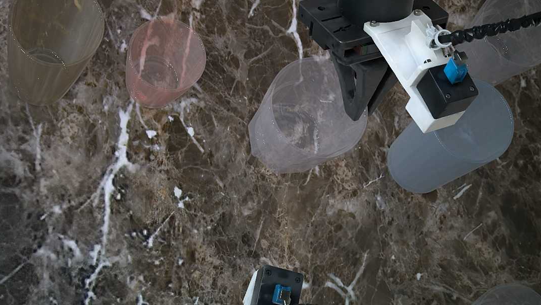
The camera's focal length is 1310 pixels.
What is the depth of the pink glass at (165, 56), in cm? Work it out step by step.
True size ≈ 8.5 cm
Edges: (165, 18), (165, 105)
Apparent size = 105 − 18 = 87 px
Depth = focal length × true size / apparent size = 1310 × 8.5 / 87 = 128.0 cm
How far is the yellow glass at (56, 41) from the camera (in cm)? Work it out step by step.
True size ≈ 8.2 cm
Edges: (7, 41), (101, 41)
Apparent size = 101 − 7 = 94 px
Depth = focal length × true size / apparent size = 1310 × 8.2 / 94 = 114.3 cm
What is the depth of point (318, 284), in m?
1.27
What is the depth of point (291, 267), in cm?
126.6
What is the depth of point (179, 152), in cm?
127.5
